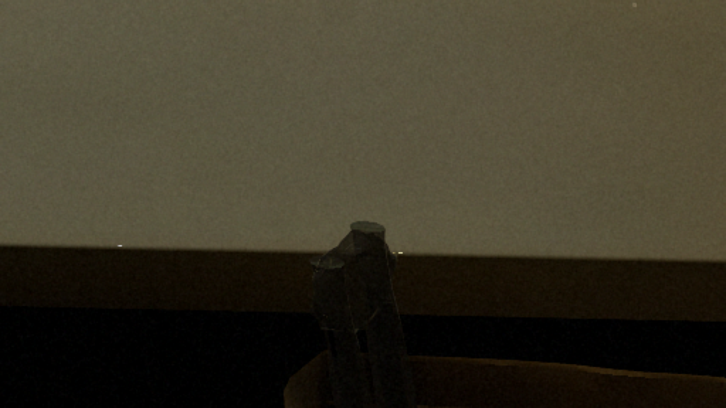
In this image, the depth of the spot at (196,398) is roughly 0.636 m.
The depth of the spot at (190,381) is 0.628 m.
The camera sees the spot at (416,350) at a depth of 0.614 m.
